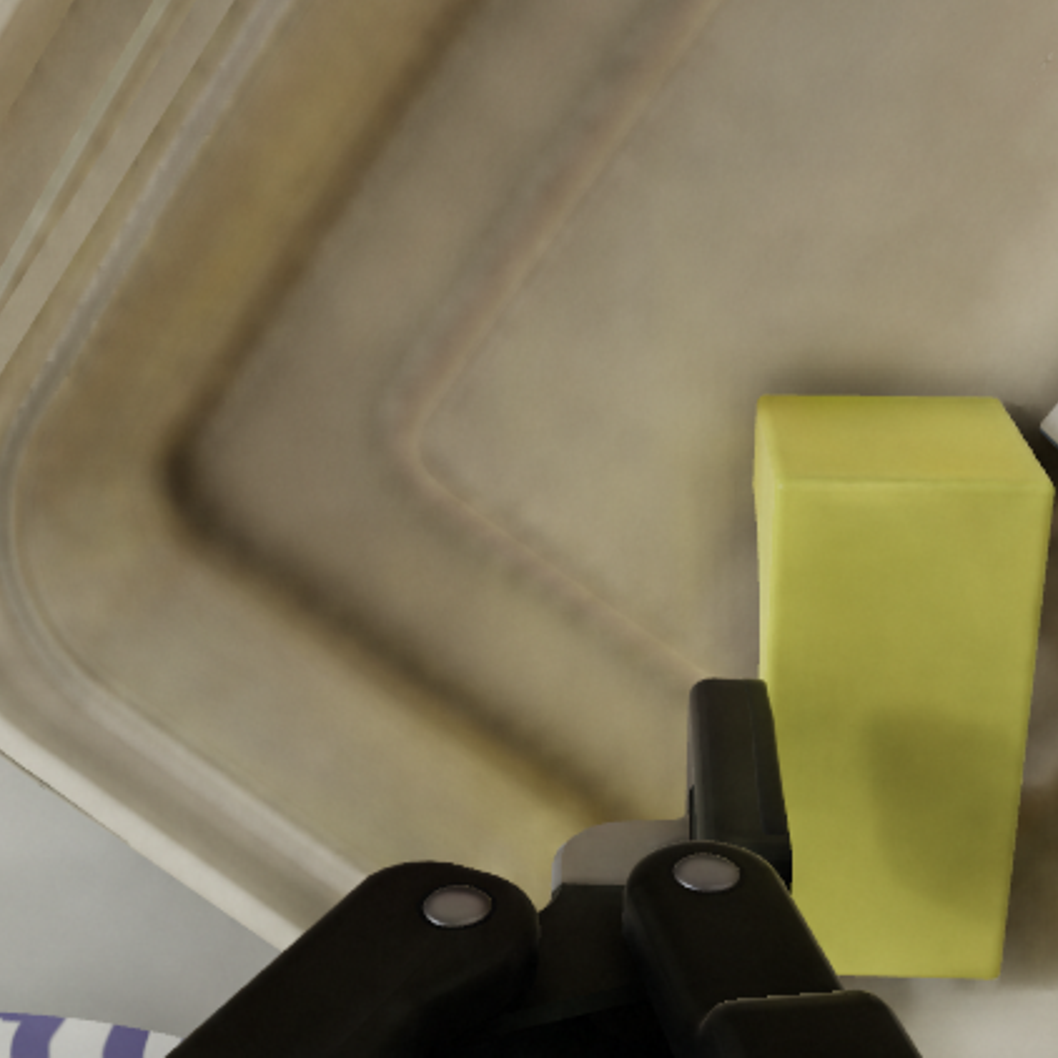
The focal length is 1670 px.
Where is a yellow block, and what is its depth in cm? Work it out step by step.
Position in the image: (856, 572)
Endpoints: (898, 977), (904, 396)
Span in pixels = sqrt((904 - 898)**2 + (977 - 396)**2) = 581 px
True span ~ 6.5 cm
Depth = focal length * true span / span in pixels = 1670 * 6.5 / 581 = 18.7 cm
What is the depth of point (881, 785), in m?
0.180
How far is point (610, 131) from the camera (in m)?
0.189
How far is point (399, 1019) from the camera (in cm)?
10.5
